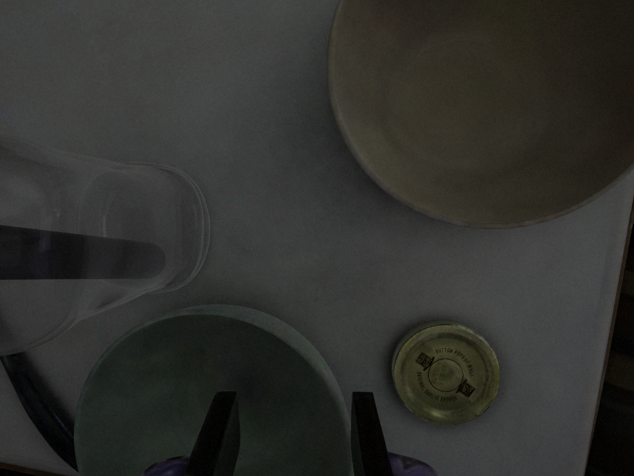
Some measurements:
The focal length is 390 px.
Which one is deeper in the image, the black spoon at (22, 383) or point (134, 375)? Reply in plain English.
My answer is the black spoon at (22, 383).
Which one is deeper in the image, point (602, 121) or the round yellow disc at (465, 372)? Reply in plain English.
My answer is the round yellow disc at (465, 372).
Which one is deeper in the image, point (413, 330) or point (353, 82)? Reply in plain English.
My answer is point (413, 330).
Checking: how far is point (406, 383) from my camera right now? Reply in plain English.
Around 0.247 metres.
From where this photo was taken, how far away is point (448, 13)? Reply in plain English.
Its depth is about 0.227 metres.
